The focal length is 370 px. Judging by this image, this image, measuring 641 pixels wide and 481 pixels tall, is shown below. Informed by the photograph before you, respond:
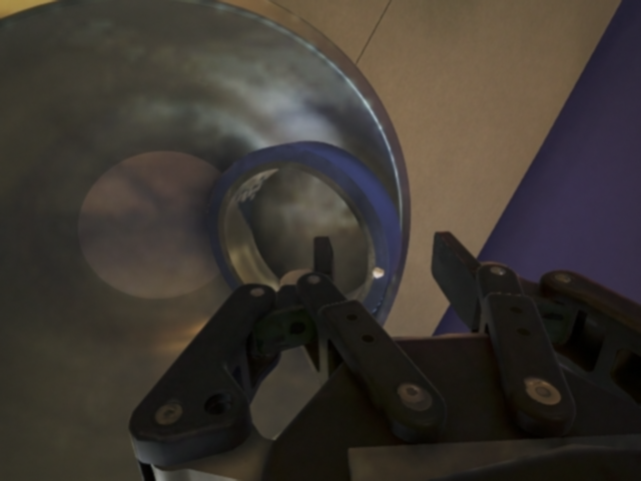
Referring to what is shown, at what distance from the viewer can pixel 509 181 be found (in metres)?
0.351

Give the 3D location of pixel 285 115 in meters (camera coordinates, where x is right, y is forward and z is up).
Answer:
(-0.016, 0.175, 0.058)

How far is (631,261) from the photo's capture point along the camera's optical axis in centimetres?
28.0

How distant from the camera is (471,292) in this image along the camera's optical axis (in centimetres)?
13.2

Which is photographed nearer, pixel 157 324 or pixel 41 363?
pixel 41 363

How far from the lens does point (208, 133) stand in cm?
18.6

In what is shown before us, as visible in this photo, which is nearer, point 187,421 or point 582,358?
point 187,421

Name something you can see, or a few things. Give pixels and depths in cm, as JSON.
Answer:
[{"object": "blue tape roll", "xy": [240, 243], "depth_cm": 20.1}]

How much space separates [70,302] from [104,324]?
0.020 m

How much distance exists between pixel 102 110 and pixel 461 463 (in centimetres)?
17.2

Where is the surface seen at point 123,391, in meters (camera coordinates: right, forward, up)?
(-0.095, 0.181, -0.073)

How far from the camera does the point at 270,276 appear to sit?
213mm

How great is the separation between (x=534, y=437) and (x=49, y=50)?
0.522 ft

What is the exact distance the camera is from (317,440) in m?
0.071

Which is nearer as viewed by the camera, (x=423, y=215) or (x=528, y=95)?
(x=423, y=215)

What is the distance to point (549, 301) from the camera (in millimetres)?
119

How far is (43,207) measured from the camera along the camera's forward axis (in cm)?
16.0

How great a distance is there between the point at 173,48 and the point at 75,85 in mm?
37
